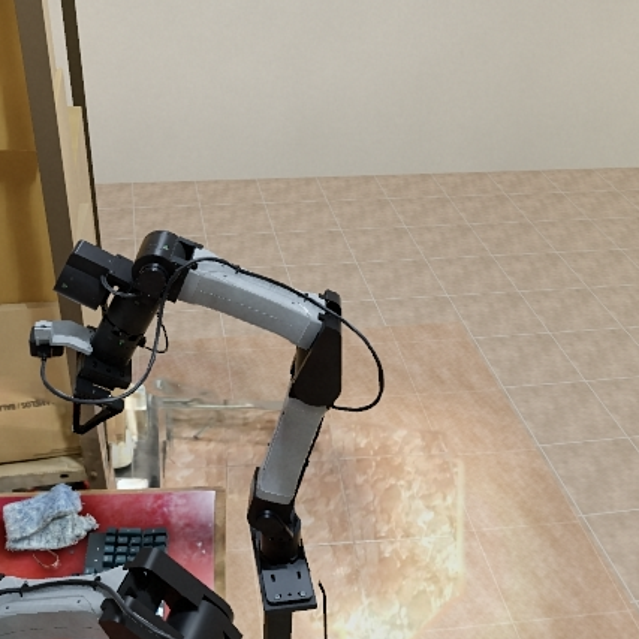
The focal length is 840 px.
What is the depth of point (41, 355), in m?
1.06
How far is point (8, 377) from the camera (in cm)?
146.9
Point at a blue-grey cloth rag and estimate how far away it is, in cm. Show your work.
Position in the image: (23, 526)
Endpoints: (6, 537), (82, 508)
Apparent size = sqrt((82 - 6)^2 + (537 - 508)^2) = 81 px
True size: about 12.4 cm
Distance from the camera = focal length * true size / apparent size = 840 * 12.4 / 81 = 128.6 cm
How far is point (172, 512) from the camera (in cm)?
142.4
